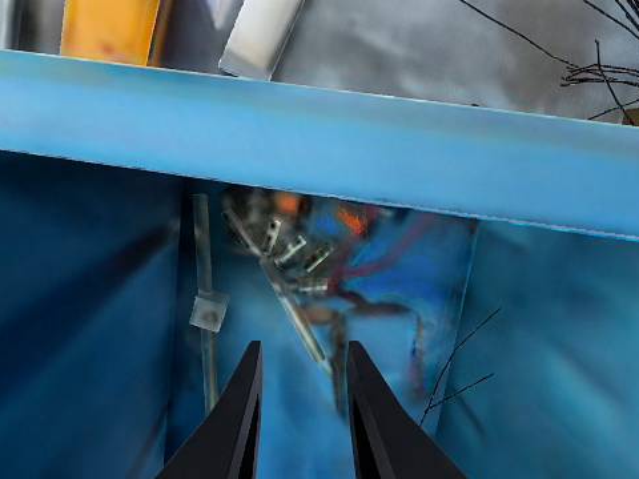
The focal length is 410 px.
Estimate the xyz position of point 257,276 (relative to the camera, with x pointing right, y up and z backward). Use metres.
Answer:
(-0.024, -0.014, -0.155)

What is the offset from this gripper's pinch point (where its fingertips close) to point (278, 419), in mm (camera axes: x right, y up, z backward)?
(-12, -39, -41)

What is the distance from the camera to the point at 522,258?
5.15 inches

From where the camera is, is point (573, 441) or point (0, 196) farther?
point (573, 441)

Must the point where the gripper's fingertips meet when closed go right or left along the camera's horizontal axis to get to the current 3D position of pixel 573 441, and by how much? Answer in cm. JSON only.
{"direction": "right", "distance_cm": 6.7}

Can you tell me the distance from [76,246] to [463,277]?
0.131 m

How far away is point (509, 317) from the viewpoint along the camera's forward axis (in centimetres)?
13.5

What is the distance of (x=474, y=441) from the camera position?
147 mm

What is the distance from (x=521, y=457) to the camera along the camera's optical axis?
0.123 metres

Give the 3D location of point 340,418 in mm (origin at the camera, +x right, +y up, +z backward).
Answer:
(8, -74, -171)

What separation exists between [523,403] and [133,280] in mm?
119

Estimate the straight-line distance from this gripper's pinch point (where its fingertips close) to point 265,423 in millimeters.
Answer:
60

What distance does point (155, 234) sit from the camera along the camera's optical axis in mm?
127

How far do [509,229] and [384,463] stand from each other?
88 millimetres

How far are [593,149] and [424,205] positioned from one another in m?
0.016

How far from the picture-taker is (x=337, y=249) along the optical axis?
15.2 cm

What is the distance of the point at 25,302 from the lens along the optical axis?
0.072 metres

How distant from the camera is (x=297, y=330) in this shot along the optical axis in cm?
15.7

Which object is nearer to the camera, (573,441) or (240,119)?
(240,119)

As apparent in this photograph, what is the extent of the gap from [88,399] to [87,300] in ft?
0.085

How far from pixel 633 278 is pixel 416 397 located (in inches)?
3.90

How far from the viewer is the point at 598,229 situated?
0.140ft

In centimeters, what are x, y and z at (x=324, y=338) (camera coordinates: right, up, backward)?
(0.2, -3.9, -16.2)

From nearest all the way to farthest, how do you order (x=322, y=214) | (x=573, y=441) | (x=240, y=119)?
(x=240, y=119) → (x=573, y=441) → (x=322, y=214)

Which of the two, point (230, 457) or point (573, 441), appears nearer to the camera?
point (230, 457)

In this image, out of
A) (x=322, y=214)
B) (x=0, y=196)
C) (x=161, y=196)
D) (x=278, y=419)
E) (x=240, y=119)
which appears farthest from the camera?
(x=278, y=419)

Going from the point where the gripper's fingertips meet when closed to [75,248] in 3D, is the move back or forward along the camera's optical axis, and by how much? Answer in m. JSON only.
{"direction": "back", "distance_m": 0.044}
